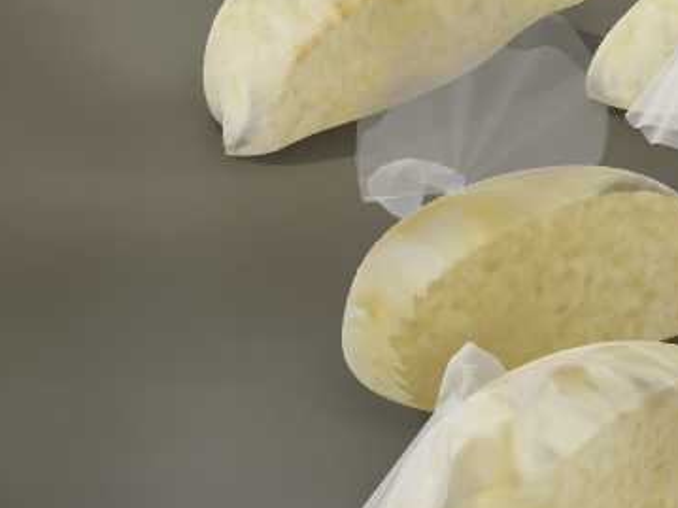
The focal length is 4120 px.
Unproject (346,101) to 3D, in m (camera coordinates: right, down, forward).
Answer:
(0.003, -0.052, 1.396)

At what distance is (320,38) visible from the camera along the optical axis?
4.548 ft

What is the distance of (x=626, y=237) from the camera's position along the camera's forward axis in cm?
124.8

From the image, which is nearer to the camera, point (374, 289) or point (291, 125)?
point (374, 289)

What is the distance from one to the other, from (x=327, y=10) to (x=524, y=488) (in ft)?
1.032

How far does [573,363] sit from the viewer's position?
45.26 inches

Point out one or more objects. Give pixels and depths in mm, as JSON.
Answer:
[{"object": "filled yellow bag", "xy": [656, 456], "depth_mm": 1147}]

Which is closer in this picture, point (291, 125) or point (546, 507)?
point (546, 507)

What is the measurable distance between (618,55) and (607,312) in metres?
0.179

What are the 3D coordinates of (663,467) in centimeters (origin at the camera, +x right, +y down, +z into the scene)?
(9.1, 6.0, 115.2)

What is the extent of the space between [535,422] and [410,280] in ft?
0.325

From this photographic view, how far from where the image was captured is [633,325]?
1.266 metres

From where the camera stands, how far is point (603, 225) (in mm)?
1240

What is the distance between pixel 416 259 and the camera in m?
1.216

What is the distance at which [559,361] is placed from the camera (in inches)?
45.37

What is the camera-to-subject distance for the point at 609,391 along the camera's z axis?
1.136 m

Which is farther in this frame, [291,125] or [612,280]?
[291,125]
